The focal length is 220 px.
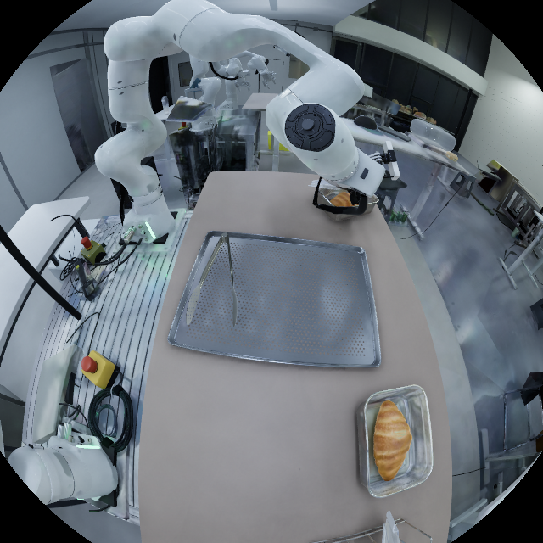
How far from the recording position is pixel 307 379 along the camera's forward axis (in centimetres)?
36.1

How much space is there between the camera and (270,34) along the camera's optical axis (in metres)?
0.214

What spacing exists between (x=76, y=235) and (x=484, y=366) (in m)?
3.175

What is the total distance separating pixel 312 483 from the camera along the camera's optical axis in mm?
245

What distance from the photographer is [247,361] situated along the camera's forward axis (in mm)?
378

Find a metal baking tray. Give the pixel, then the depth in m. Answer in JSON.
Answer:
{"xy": [199, 265], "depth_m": 0.502}

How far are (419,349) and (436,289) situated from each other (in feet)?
5.154

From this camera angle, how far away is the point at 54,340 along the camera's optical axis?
470 millimetres

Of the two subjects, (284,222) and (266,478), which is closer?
(266,478)

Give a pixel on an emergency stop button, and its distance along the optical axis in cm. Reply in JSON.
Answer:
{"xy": [102, 375], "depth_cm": 39.7}

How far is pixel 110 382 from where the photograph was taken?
0.423 m

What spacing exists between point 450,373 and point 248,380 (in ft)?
5.162

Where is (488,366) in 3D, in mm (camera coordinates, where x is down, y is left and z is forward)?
(763, -1748, 1082)

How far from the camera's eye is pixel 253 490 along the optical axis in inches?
9.26

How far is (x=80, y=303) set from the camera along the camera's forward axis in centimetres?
56.4

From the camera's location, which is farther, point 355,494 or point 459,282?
point 459,282

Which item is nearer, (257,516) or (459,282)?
(257,516)

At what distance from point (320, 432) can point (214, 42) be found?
0.669 meters

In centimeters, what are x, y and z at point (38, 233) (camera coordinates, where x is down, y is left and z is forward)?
(-15.4, 95.2, 55.0)
